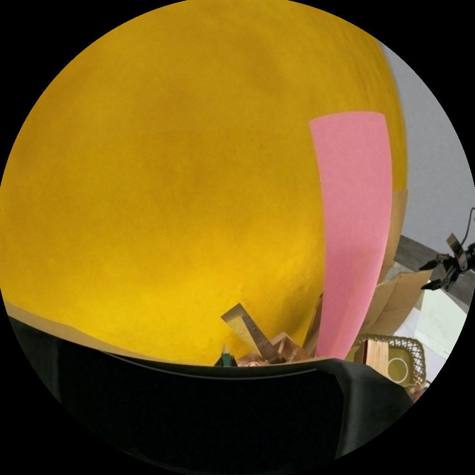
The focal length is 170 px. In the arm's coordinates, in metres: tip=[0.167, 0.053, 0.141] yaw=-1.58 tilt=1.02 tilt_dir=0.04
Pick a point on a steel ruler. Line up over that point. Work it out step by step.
Steel ruler: pixel (238, 323)
Spot straight below the gripper: (238, 389)
Gap right in the picture ≈ 0.009 m
Gap up in the picture ≈ 0.048 m
Picture right, in the arm's axes = (cos(yaw), sin(yaw)) = (cos(-1.58), sin(-1.58)) = (-0.009, -1.000)
Picture up, in the arm's axes = (-sin(yaw), cos(yaw)) = (1.000, -0.009)
Move = gap right × picture right + gap up × picture up = 0.009 × (-0.009, -1.000) + 0.048 × (1.000, -0.009) = (0.048, -0.009) m
New position = tip + move = (0.167, 0.053) + (0.048, -0.009) = (0.215, 0.044) m
Distance to move = √(0.048² + (-0.009)²) = 0.049 m
Already lined up (within 0.02 m)? 0.049 ≥ 0.02, so no
